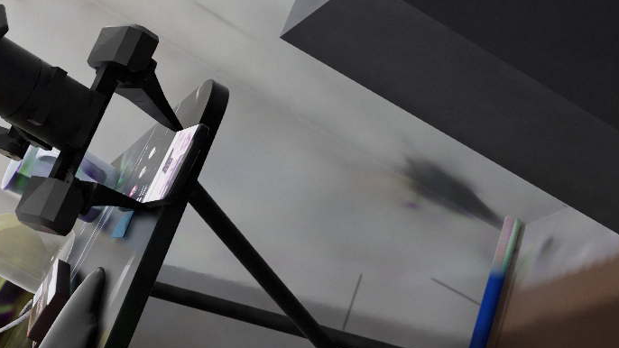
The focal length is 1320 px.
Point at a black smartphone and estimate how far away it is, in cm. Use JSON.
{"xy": [170, 151], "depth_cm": 113.8}
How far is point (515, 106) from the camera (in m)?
1.003
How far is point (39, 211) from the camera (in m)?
1.060
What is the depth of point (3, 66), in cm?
102.7
